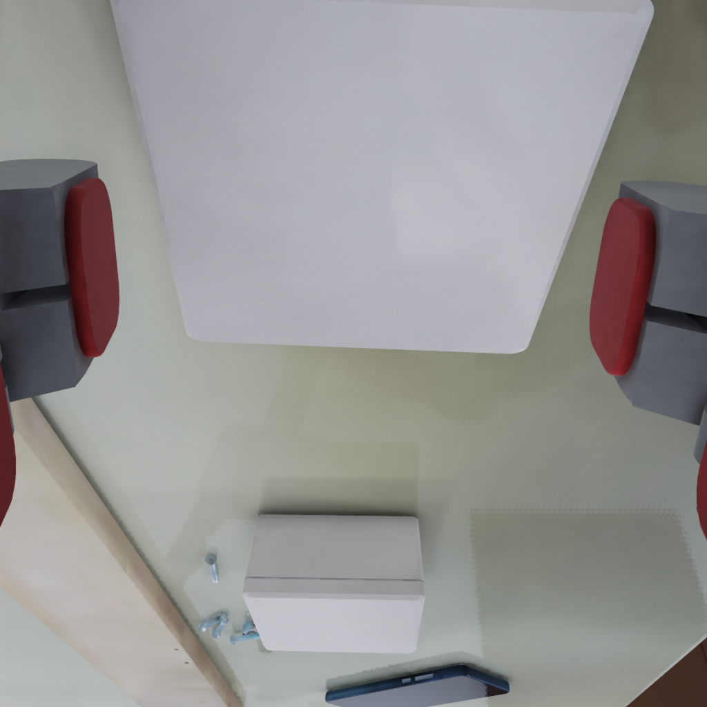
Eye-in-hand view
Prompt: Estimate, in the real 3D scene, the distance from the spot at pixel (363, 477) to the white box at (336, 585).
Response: Roughly 5.3 centimeters.

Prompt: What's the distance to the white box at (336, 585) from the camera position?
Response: Roughly 30.9 centimeters.

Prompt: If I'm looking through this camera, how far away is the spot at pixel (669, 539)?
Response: Roughly 34.9 centimeters.

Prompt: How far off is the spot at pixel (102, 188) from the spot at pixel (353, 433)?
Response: Roughly 17.1 centimeters.

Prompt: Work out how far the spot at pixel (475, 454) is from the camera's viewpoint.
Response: Roughly 28.8 centimeters.

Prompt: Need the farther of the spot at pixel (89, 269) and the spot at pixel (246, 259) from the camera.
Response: The spot at pixel (246, 259).

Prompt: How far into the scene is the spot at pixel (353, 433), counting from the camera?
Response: Roughly 27.8 centimeters.

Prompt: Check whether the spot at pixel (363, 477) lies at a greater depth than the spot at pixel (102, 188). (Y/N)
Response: Y.

